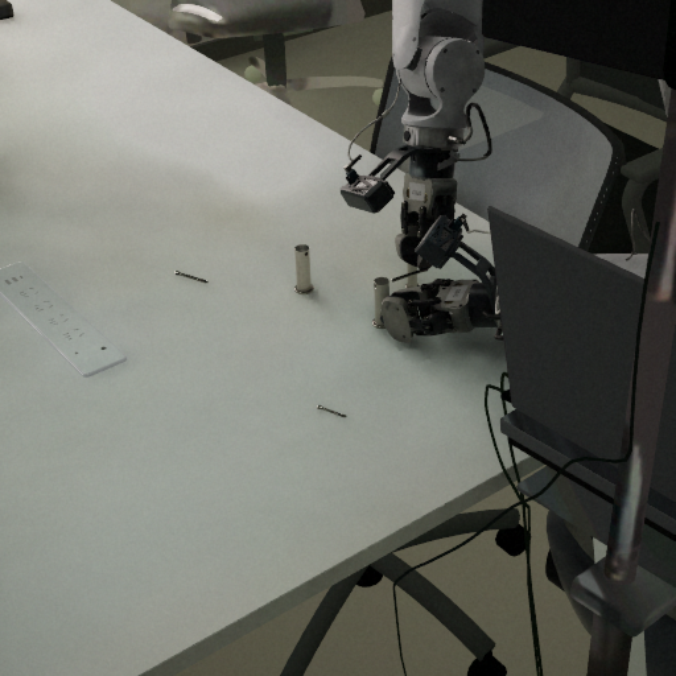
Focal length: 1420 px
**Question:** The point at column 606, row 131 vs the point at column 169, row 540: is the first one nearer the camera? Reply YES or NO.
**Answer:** NO

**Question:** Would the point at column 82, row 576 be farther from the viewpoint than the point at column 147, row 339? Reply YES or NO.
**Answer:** NO

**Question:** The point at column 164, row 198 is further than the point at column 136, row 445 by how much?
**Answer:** 0.48 m

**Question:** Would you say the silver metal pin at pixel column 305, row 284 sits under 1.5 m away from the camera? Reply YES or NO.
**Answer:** NO

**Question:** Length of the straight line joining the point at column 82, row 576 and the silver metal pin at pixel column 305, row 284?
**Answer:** 0.57 m

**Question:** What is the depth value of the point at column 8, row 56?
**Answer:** 2.56 m

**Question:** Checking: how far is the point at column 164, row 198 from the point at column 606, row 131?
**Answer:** 0.66 m

